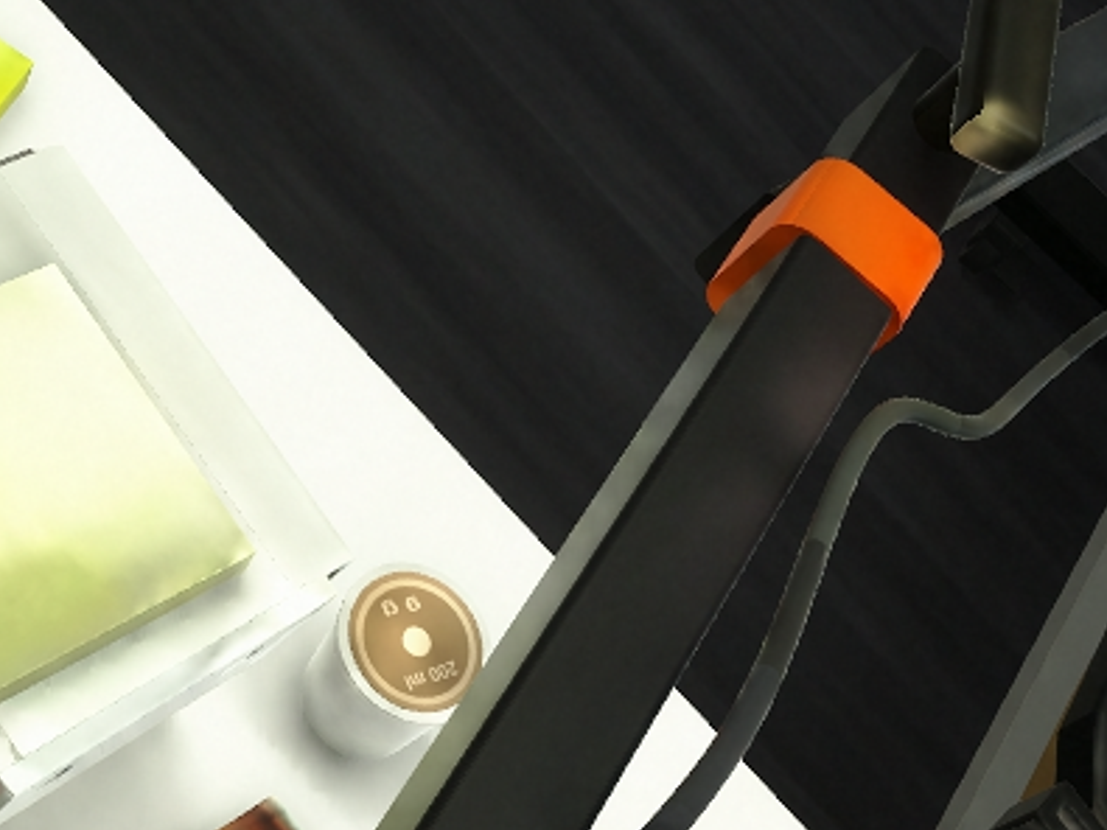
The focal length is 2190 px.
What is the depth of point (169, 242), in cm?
66.5
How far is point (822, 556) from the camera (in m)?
0.281
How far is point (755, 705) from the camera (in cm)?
24.2
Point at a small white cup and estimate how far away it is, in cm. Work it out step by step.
Location: (379, 635)
Edges: (336, 748), (449, 577)
Apparent span = √((449 − 336)² + (748 − 577)²) = 205 px
Physical span ≈ 6.0 cm
Depth = focal length × physical span ÷ apparent span = 2190 × 6.0 ÷ 205 = 64.1 cm
